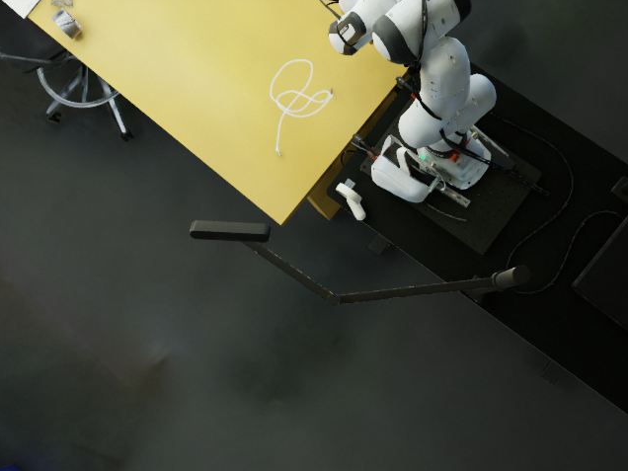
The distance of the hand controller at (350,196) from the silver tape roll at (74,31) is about 108 cm.
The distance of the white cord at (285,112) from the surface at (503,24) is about 147 cm.
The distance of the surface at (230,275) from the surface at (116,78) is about 116 cm.
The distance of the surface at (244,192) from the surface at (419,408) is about 138 cm.
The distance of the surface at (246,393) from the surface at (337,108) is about 150 cm.
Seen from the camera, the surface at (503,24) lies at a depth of 307 cm.
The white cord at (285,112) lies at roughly 212 cm from the camera.
